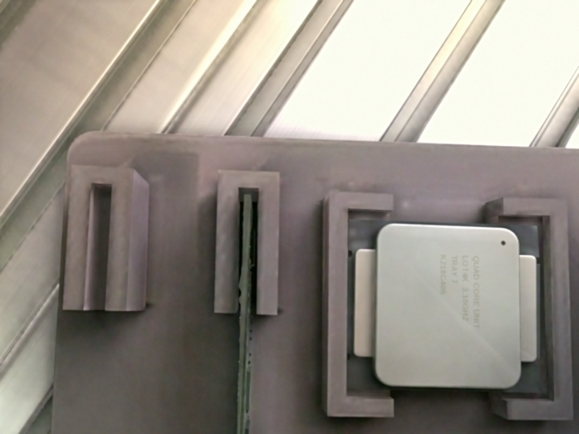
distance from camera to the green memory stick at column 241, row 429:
0.14 meters
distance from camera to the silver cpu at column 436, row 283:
0.16 meters
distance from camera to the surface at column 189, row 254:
0.17 meters
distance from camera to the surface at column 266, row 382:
0.17 meters
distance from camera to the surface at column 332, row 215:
0.16 meters
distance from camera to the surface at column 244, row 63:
0.18 meters
